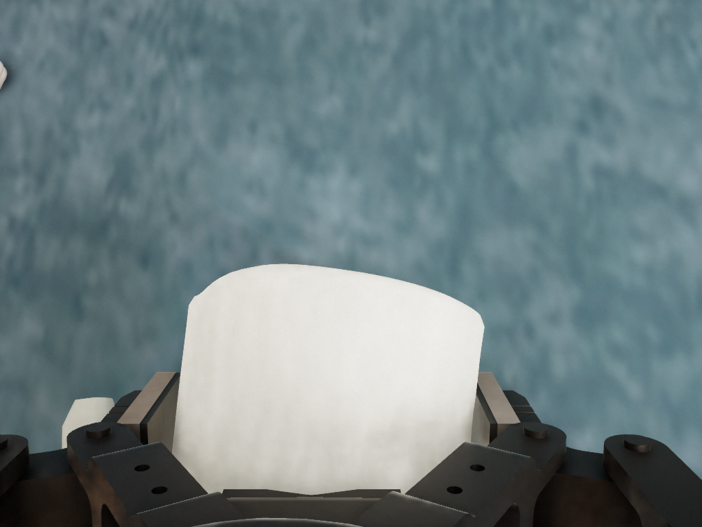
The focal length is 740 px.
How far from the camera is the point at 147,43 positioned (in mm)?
263

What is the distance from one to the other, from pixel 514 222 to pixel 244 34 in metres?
0.112

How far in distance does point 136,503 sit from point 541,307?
0.148 metres

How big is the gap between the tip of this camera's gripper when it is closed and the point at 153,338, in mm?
89

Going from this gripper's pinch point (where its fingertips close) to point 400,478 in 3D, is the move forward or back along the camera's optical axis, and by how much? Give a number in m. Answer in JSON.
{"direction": "back", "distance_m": 0.051}

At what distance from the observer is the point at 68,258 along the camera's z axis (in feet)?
0.878

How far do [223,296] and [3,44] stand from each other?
181 mm

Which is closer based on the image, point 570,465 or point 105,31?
point 570,465

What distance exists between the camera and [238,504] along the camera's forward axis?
4.82 inches

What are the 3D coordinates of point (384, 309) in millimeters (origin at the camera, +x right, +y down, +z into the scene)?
(7, 9, 149)

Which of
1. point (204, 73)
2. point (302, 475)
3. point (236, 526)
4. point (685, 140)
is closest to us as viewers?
point (236, 526)

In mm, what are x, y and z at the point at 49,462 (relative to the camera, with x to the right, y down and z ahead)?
(-60, 39, 147)

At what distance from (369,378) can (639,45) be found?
0.468 feet

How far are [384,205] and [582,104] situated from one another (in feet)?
0.223

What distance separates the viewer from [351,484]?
141 mm

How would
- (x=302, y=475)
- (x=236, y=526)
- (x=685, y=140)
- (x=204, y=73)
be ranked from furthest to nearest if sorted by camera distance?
1. (x=204, y=73)
2. (x=685, y=140)
3. (x=302, y=475)
4. (x=236, y=526)

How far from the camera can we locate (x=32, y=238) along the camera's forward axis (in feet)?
0.891

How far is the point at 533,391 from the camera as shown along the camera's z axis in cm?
22.6

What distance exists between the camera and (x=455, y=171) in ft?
0.768

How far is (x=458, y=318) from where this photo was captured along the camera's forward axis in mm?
156

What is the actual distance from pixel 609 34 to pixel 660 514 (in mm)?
155

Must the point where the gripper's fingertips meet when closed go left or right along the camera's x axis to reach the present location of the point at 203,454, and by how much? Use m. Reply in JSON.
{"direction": "left", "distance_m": 0.023}

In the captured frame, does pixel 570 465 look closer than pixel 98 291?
Yes

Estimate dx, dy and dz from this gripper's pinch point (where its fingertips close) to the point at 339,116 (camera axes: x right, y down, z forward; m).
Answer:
(0.003, -0.086, 0.049)

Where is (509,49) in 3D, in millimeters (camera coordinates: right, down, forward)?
(50, -67, 231)

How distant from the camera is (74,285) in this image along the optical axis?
0.875ft

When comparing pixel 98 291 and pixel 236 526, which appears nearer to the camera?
pixel 236 526
